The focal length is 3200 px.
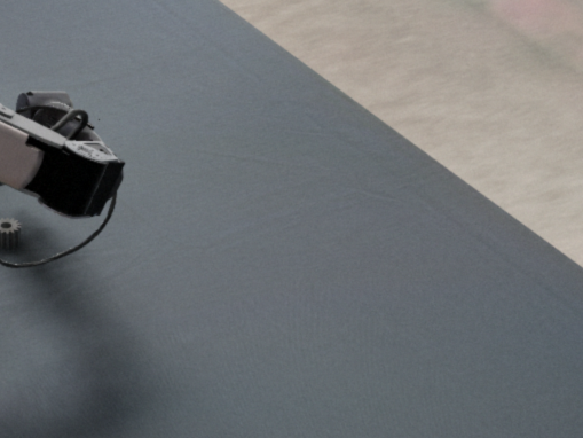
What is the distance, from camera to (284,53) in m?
4.93

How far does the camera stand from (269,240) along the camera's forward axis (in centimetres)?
447.8

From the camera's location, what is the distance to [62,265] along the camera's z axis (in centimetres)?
440.5

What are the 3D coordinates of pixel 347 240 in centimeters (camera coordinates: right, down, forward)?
(7.9, 3.0, 448.6)

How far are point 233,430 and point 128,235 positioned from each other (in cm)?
47.7

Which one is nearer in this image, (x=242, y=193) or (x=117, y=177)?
(x=117, y=177)

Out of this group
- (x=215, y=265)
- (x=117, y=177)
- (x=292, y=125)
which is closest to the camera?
(x=117, y=177)

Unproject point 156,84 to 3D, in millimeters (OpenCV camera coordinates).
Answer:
(-204, -203, 4832)

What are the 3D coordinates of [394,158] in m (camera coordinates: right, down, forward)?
(0.151, -0.088, 4.676)

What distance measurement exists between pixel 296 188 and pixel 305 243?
145mm

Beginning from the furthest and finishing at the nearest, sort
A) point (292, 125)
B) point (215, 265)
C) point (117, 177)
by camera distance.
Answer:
point (292, 125) → point (215, 265) → point (117, 177)

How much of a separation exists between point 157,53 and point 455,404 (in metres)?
0.99

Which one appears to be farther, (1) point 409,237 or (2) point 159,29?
(2) point 159,29

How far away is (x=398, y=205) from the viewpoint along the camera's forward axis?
4.57 metres

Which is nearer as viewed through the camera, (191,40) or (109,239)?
(109,239)

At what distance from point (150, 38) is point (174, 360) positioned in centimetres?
86.6

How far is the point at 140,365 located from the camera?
4211 mm

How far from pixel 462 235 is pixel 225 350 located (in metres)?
0.45

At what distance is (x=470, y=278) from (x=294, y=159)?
1.258 ft

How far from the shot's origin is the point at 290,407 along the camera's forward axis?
4.14m

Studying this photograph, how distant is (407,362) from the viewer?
4238 millimetres

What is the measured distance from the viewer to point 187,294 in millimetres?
4357

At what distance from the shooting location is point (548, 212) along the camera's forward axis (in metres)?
6.25
